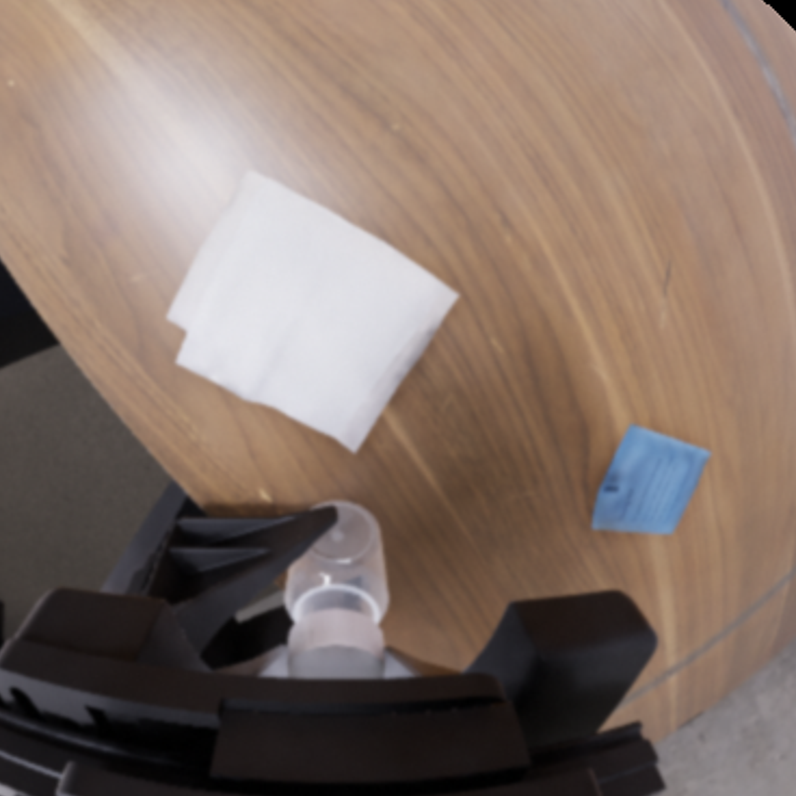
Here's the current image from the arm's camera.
From the fingertips, the distance to the white tissue comes to 14 cm.
For the fingers to line up with the blue flat rectangle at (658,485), the hand should shift 20 cm to the right.
The approach-axis offset between the TCP and the blue flat rectangle is 8 cm.
